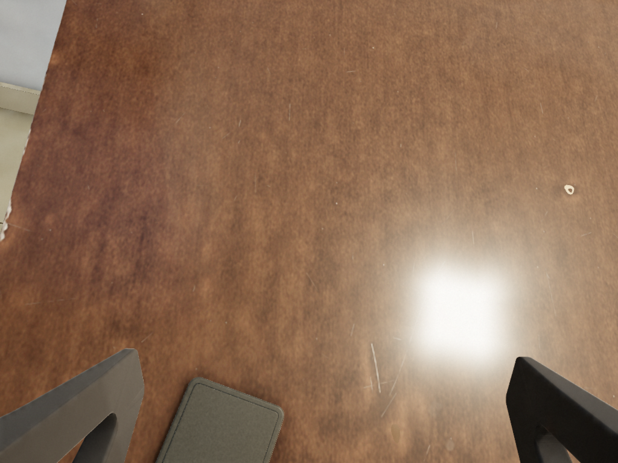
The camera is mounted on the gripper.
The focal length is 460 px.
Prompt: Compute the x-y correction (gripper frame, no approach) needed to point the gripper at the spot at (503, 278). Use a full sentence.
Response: Aligning the claw with the spot at (503, 278) in the gripper's frame takes 5.5 inches to the right and 4.6 inches down.

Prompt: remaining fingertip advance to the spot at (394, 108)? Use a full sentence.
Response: Measured along the approach axis, the fingertips are short of the spot at (394, 108) by 12.9 inches.

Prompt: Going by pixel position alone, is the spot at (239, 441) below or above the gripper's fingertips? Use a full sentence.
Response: The spot at (239, 441) appears below the gripper's fingertips in the image.

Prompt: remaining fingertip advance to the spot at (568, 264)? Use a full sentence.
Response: Measured along the approach axis, the fingertips are short of the spot at (568, 264) by 10.0 inches.

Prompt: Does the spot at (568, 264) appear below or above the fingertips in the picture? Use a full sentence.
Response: The spot at (568, 264) appears above the fingertips in the picture.

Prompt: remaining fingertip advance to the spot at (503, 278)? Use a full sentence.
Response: Measured along the approach axis, the fingertips are short of the spot at (503, 278) by 9.1 inches.

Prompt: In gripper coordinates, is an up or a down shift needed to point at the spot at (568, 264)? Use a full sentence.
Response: For pointing at the spot at (568, 264), the required vertical shift in the gripper frame is down.

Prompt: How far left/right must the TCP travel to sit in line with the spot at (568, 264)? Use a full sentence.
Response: The lateral shift required before the jaws line up with the spot at (568, 264) is 7.9 inches to the right.

